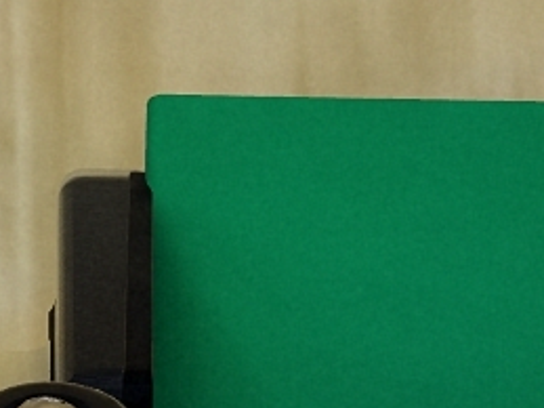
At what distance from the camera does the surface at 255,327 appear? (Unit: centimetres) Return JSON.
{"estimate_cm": 15.2}
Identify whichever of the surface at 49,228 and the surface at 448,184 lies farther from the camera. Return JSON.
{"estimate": "surface at 49,228"}
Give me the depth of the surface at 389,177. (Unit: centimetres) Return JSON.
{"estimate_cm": 16.2}
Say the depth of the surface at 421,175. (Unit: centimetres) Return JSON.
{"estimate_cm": 16.2}
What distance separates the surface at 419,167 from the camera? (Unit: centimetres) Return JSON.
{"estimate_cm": 16.3}
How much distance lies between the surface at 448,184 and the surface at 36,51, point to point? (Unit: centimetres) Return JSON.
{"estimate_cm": 10.7}
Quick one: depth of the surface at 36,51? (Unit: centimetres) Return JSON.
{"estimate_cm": 25.6}
